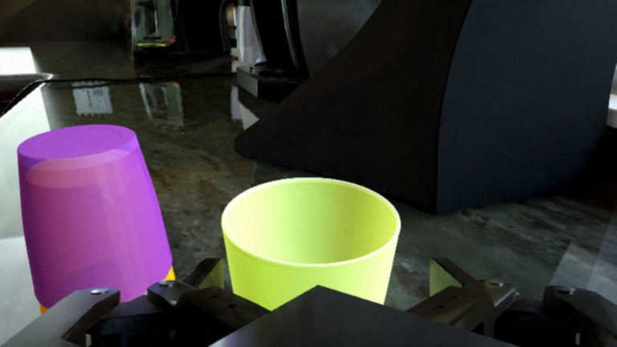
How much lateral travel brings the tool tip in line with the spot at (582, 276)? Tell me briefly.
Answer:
Roughly 174 millimeters to the right.
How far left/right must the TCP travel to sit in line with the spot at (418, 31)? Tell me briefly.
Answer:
Around 96 millimeters to the right.
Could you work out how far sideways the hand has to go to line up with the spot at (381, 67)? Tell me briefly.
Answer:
Should be 69 millimeters to the right.
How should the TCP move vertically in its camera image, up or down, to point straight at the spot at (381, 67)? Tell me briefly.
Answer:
It's up.
